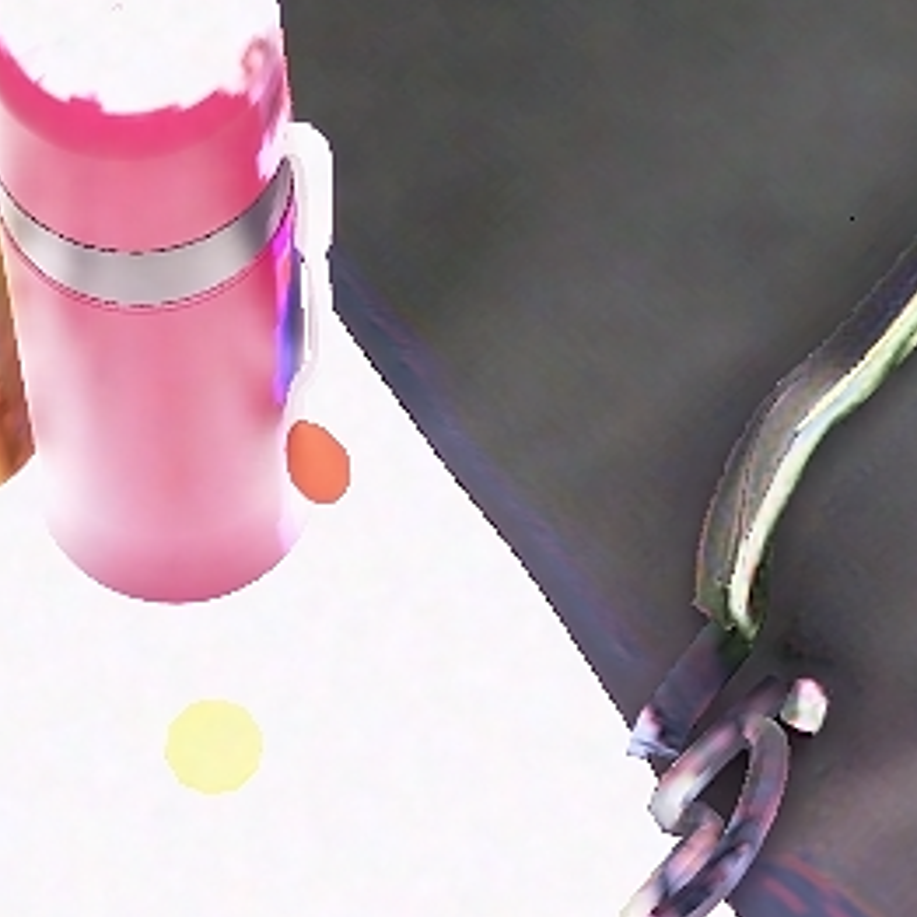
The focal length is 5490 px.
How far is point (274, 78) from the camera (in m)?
1.157
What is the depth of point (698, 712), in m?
1.329
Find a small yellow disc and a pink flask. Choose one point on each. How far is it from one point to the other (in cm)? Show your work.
Small yellow disc: pixel (211, 764), depth ≈ 131.6 cm
Pink flask: pixel (106, 341), depth ≈ 121.6 cm
Gap in the image plane ≈ 9.8 cm
Depth gap = 131.6 - 121.6 = 10.0 cm
Total distance = √(gap in the image plane² + depth gap²) = √(9.8² + 10.0²) = 14.0 cm
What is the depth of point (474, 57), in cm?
140.8
